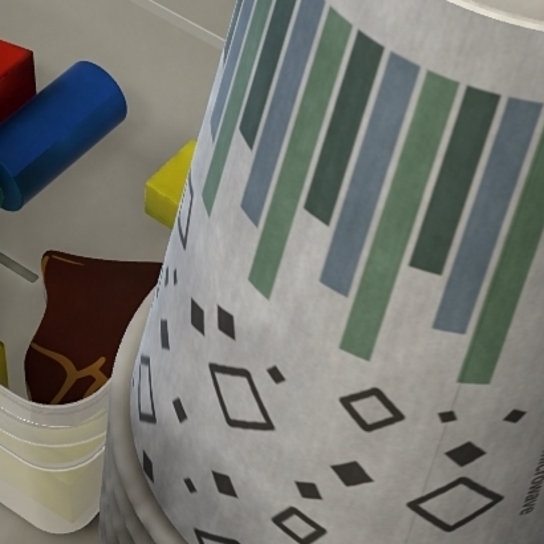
| distant one of the surface at (275, 519), the blue cylinder seen at (28, 151) | blue cylinder seen at (28, 151) |
| depth reading for the surface at (80, 126) (inches) | 21.6 |
| the surface at (36, 398) range from camera (inches) | 19.2 |
| nearer the camera, the surface at (289, 199) or the surface at (106, 81) | surface at (289, 199) |
